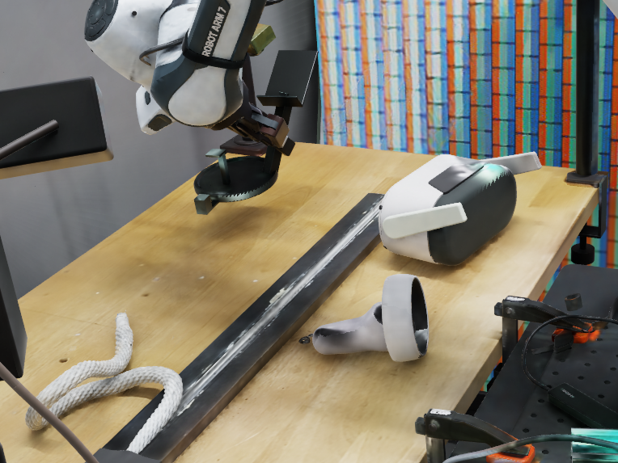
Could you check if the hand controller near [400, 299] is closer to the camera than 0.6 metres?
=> No.
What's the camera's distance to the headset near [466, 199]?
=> 1.32 metres.
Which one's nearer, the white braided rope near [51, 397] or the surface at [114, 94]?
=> The white braided rope near [51, 397].
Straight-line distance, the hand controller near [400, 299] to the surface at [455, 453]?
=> 0.18 metres.
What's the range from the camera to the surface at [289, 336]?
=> 1.23 metres.
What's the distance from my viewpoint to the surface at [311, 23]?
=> 2.16 metres.
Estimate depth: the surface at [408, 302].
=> 1.12 metres.
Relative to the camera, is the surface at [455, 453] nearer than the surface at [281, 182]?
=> Yes.
